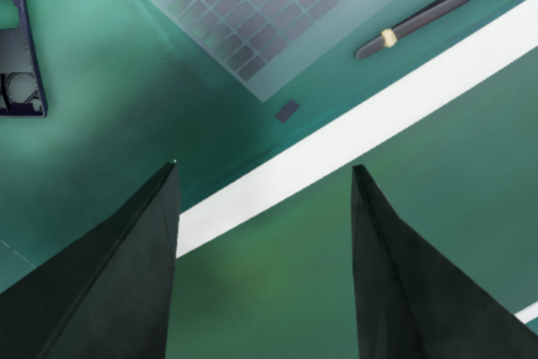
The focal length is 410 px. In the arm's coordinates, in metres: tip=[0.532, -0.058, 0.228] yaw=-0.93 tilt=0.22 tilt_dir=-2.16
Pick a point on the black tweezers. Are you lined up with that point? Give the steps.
Black tweezers: at (439, 11)
Where the gripper would land: (264, 22)
Error right in the image ≈ 0.110 m
Error up in the image ≈ 0.009 m
Image right, in the arm's axes = (cos(yaw), sin(yaw)) = (cos(-0.93), sin(-0.93)) = (0.598, -0.802)
Image up, in the arm's axes = (-sin(yaw), cos(yaw)) = (0.802, 0.598)
Move = error right * image right + error up * image up = 0.110 * (0.598, -0.802) + 0.009 * (0.802, 0.598) = (0.073, -0.083) m
New position = tip + move = (0.532, -0.058) + (0.073, -0.083) = (0.605, -0.141) m
Length of the move = sqrt(0.073^2 + (-0.083)^2) = 0.111 m
Lined up (within 0.02 m)? 0.111 >= 0.02, so no
